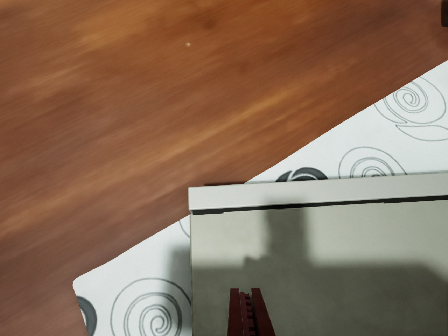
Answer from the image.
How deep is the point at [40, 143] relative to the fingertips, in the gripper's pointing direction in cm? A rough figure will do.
13
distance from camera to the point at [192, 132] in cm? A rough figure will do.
24
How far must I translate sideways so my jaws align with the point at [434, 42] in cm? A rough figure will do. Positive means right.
21
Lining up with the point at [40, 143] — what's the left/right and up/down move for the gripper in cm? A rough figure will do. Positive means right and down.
[-17, -7]
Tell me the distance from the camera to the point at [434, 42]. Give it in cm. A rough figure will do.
28
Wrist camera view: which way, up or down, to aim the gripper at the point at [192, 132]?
up
